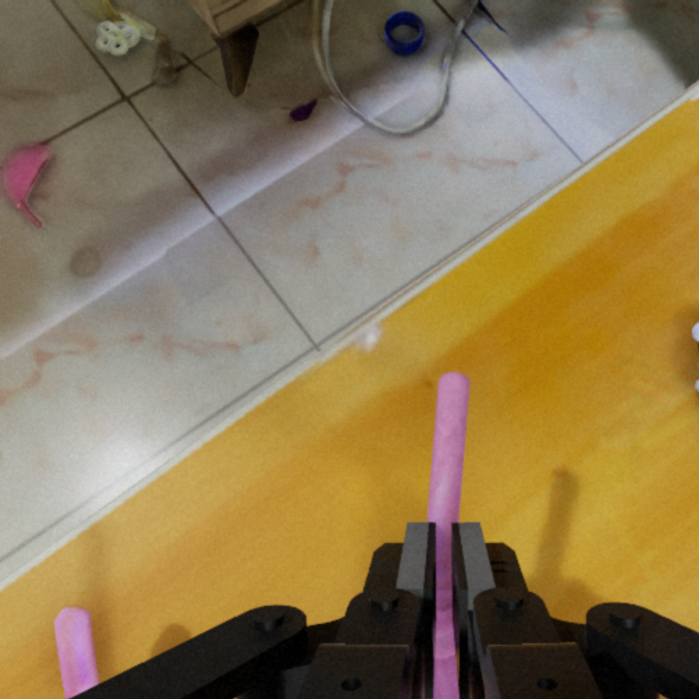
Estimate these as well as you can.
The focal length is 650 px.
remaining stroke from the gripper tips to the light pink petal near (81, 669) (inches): 0.5
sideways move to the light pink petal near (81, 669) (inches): left: 3.7
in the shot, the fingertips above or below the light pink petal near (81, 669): above
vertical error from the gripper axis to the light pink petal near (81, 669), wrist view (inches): down: 1.3
